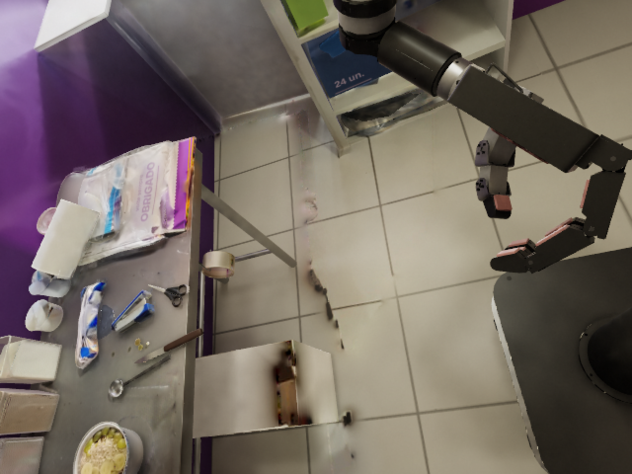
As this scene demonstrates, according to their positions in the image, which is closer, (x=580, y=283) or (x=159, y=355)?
(x=159, y=355)

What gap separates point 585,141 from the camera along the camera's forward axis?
32.6 centimetres

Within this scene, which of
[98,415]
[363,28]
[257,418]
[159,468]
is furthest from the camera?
[257,418]

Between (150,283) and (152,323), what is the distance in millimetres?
105

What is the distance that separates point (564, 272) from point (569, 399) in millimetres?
320

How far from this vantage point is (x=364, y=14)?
42.4 centimetres

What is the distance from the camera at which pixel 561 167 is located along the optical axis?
0.339 m

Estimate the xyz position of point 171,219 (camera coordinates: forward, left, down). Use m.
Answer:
(1.016, 0.380, -0.045)

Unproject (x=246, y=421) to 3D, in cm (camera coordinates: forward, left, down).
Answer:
(120.9, 21.8, 57.6)

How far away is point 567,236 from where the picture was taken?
349mm

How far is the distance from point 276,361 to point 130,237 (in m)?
0.587

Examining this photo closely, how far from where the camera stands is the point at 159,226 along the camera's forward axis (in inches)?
39.59

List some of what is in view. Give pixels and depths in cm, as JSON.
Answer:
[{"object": "small knife", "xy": [181, 340], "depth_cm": 86.0}, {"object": "white paper roll", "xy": [60, 232], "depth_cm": 100.7}]

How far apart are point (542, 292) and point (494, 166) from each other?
0.713m

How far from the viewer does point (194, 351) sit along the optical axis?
0.886m

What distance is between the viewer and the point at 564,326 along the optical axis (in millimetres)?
989

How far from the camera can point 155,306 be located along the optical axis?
0.938 metres

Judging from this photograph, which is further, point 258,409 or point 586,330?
point 258,409
